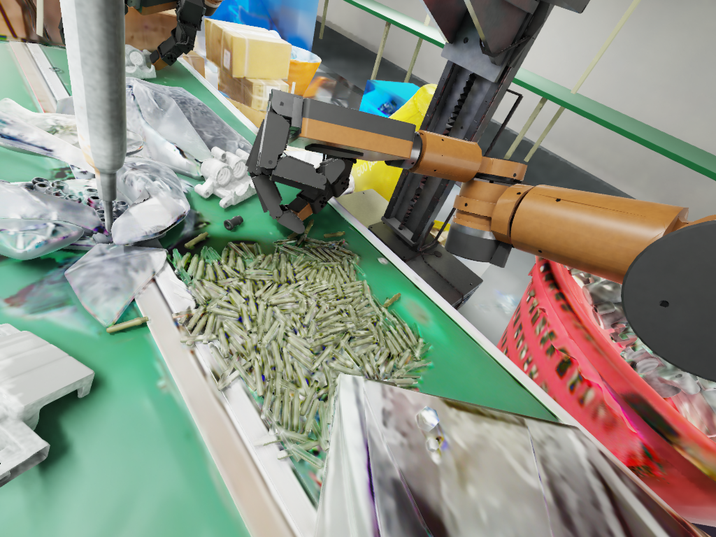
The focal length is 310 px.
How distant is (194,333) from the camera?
0.909 ft

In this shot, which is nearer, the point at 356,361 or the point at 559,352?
the point at 356,361

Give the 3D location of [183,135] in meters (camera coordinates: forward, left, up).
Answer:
(0.417, 0.236, 0.181)

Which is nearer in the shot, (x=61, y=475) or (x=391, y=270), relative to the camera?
(x=61, y=475)

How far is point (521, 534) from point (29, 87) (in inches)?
33.82

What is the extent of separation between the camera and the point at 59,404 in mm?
224

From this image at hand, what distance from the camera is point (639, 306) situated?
208mm

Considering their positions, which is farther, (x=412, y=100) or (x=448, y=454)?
(x=412, y=100)

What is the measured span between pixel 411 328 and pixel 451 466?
0.14 m

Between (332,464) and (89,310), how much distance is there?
24.4 centimetres

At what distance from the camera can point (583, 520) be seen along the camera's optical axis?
256 mm

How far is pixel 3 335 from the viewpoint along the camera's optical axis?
0.23 meters

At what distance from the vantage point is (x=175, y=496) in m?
0.21

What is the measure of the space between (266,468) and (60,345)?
0.20m

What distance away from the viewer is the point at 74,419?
0.22 meters

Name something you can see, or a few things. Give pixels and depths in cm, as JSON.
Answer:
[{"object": "hanging screwdriver", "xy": [96, 103], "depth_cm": 23.6}]

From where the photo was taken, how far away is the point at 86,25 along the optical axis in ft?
0.67

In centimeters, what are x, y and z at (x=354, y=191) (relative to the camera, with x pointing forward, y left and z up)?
(131.3, 1.3, 33.0)
